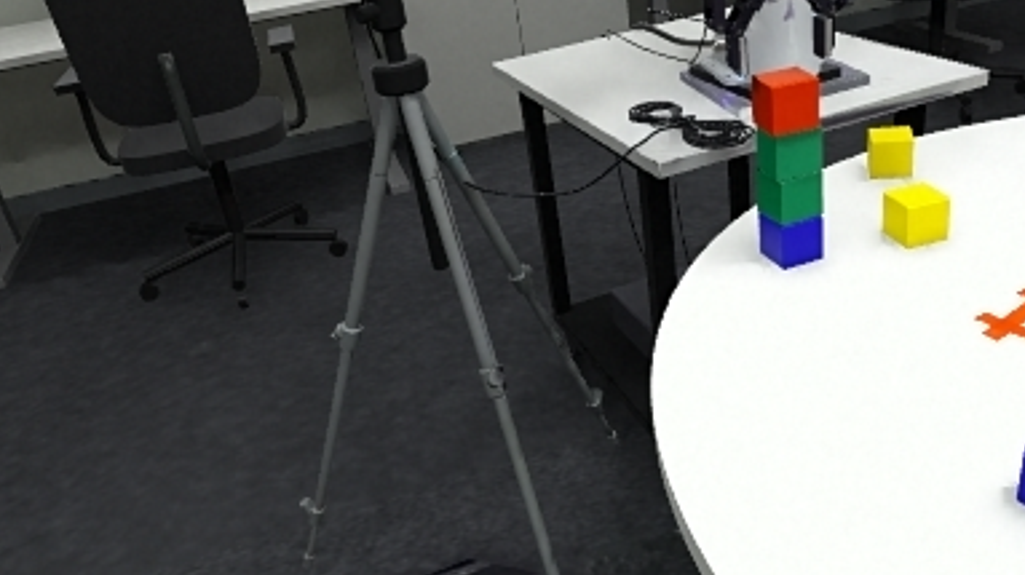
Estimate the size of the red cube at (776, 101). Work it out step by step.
Physical span ≈ 6.3 cm
Edges: (752, 101), (818, 101)
Apparent span = 818 - 752 = 66 px
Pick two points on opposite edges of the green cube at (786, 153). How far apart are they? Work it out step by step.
Physical span ≈ 6.2 cm
Edges: (757, 153), (820, 153)
Apparent span = 820 - 757 = 63 px
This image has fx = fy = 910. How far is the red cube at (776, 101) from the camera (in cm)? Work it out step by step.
Distance = focal length * physical span / apparent span = 910 * 6.3 / 66 = 86.9 cm
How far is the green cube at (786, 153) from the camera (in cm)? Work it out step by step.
Distance = focal length * physical span / apparent span = 910 * 6.2 / 63 = 89.6 cm
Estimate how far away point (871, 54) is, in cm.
162.6
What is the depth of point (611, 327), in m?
2.092
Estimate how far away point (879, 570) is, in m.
0.586
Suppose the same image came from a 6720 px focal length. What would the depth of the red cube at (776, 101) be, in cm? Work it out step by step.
Distance = focal length * physical span / apparent span = 6720 * 6.3 / 66 = 641.5 cm
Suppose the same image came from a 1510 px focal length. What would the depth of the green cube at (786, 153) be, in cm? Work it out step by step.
Distance = focal length * physical span / apparent span = 1510 * 6.2 / 63 = 148.6 cm
